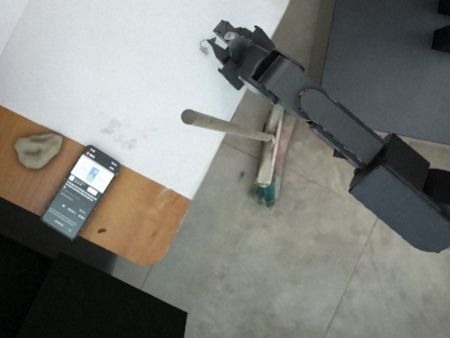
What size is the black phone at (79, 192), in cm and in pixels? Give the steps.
Physical span ≈ 16.1 cm
Endpoints: (56, 230), (105, 153)
Span in pixels = √((105 − 56)² + (230 − 153)²) = 91 px
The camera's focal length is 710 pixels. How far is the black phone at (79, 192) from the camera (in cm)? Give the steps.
Depth = focal length × physical span ÷ span in pixels = 710 × 16.1 ÷ 91 = 125.6 cm
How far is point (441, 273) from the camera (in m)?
2.021
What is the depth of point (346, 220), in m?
2.019
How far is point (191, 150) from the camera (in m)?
1.287
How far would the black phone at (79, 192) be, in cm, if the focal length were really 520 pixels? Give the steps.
Depth = focal length × physical span ÷ span in pixels = 520 × 16.1 ÷ 91 = 92.0 cm
